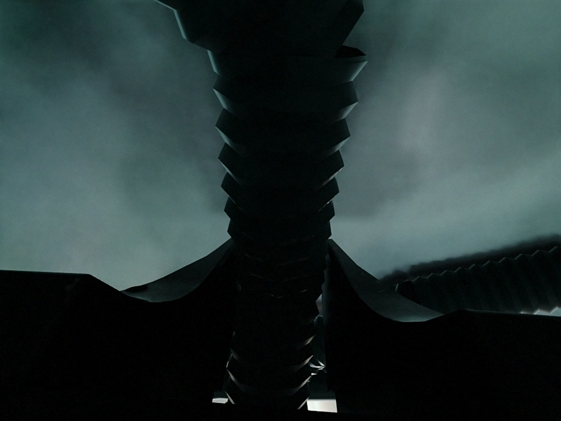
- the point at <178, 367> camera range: 7 centimeters
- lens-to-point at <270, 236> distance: 8 centimeters
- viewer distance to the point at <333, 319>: 11 centimeters
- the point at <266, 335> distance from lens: 11 centimeters
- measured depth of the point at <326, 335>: 12 centimeters
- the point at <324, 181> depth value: 8 centimeters
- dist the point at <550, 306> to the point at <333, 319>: 15 centimeters
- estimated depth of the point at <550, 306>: 17 centimeters
